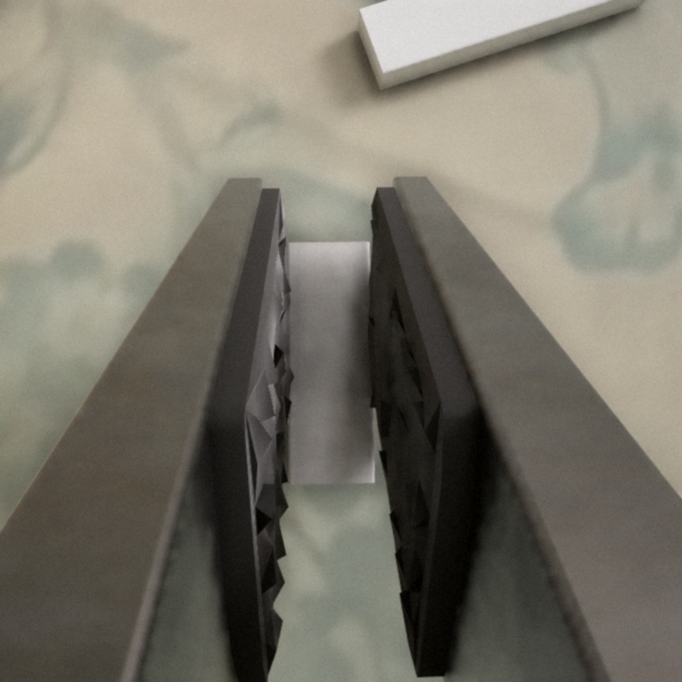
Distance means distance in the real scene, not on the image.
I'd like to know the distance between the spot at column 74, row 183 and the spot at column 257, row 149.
2.7 cm.
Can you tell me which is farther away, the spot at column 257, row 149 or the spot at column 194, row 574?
The spot at column 257, row 149.
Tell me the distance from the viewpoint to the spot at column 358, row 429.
7.9 cm.
